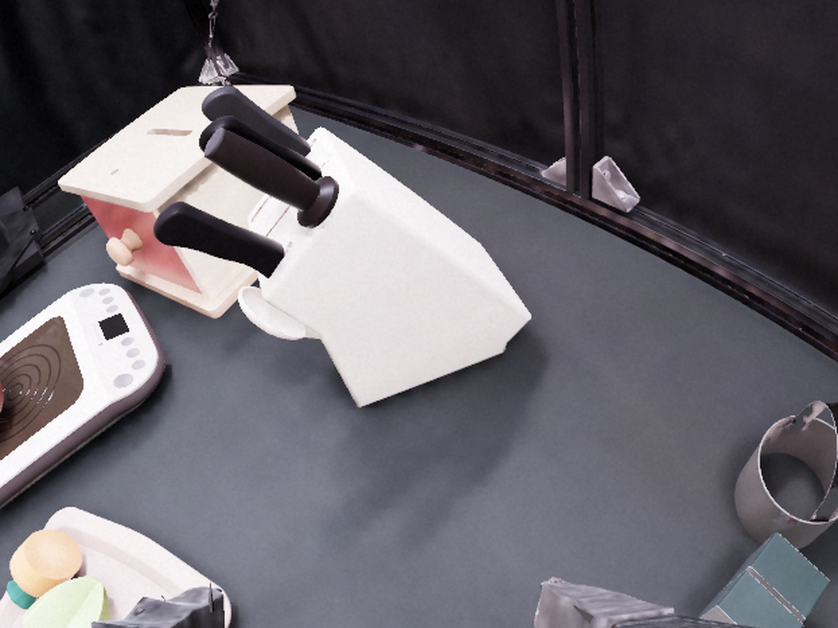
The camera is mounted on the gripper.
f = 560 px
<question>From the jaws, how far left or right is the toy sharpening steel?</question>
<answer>1.5 in to the left</answer>
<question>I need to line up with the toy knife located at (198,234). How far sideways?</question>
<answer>2.7 in to the left</answer>
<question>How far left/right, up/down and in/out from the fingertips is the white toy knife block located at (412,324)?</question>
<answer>0.9 in to the right / 1.0 in up / 7.0 in forward</answer>
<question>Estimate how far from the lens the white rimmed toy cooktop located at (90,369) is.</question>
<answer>13.6 in</answer>
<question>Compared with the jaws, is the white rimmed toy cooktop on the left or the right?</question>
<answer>left</answer>
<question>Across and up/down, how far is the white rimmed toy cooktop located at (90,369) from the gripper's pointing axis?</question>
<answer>7.2 in to the left / 0.6 in down</answer>
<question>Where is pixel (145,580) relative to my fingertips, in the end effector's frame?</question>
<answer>4.7 in to the left / 4.3 in down / 5.8 in forward</answer>
